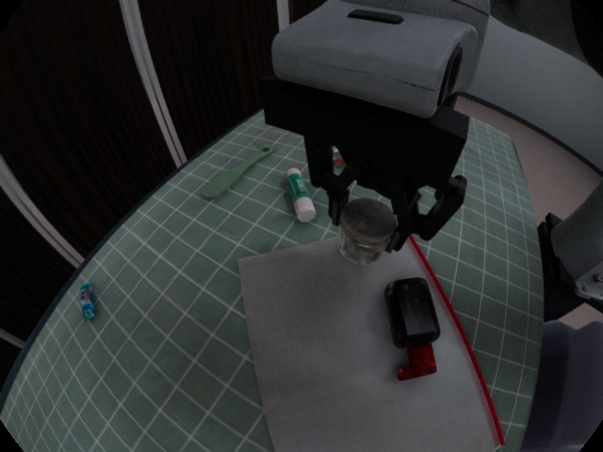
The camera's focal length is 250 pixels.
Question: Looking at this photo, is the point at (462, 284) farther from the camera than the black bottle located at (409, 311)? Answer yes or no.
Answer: Yes.

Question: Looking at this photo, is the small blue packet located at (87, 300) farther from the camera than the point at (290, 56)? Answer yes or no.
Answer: Yes.

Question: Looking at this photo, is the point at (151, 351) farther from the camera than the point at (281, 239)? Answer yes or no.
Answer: No.

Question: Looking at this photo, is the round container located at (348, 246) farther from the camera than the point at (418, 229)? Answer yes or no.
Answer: Yes.

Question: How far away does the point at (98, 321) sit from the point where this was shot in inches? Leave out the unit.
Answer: 9.6

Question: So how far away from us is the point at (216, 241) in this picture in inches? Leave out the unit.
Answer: 12.9

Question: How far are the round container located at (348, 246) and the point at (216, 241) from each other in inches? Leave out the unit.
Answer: 7.3

